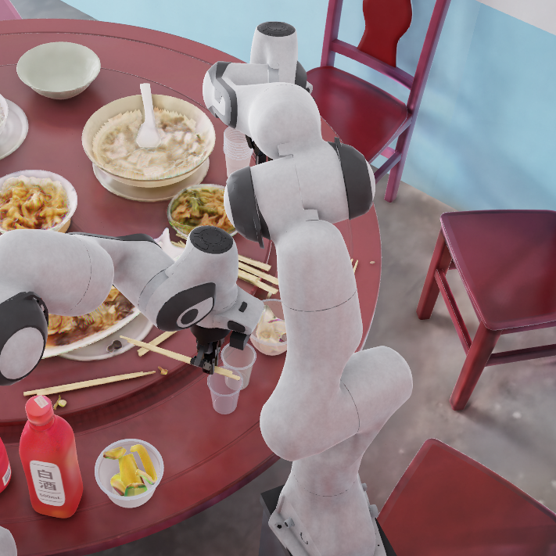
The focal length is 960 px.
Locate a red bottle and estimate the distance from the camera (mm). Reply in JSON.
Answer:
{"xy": [60, 482], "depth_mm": 1593}

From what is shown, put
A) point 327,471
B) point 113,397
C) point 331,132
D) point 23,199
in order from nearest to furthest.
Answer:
point 327,471 → point 113,397 → point 23,199 → point 331,132

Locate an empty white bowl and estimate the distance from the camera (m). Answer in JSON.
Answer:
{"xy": [63, 74], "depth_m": 2.446}

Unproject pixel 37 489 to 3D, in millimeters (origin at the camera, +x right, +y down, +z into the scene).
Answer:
(-405, 356, 1620)

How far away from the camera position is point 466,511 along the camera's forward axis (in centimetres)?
212.8

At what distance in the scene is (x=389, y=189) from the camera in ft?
10.900

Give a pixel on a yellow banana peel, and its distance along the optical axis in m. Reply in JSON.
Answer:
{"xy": [128, 471], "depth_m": 1.712}

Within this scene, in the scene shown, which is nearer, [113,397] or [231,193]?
[231,193]

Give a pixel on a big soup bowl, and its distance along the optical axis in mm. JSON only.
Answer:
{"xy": [170, 159], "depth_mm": 2230}

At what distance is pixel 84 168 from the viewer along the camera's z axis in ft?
7.331

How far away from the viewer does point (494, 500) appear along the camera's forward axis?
2149 millimetres

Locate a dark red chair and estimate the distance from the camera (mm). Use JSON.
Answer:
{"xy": [495, 256], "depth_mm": 2647}

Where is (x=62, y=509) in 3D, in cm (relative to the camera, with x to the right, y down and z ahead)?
(-37.2, 39.9, 165.9)

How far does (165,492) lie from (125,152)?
851 millimetres

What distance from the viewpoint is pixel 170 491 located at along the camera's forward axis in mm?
1741

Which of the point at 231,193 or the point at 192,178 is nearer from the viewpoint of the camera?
the point at 231,193

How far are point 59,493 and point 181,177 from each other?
793 millimetres

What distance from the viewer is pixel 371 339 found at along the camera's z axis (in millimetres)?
2957

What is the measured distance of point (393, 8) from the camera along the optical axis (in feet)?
9.637

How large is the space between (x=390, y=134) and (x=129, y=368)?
1.409 m

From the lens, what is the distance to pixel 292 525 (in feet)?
5.425

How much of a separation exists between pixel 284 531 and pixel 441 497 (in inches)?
23.34
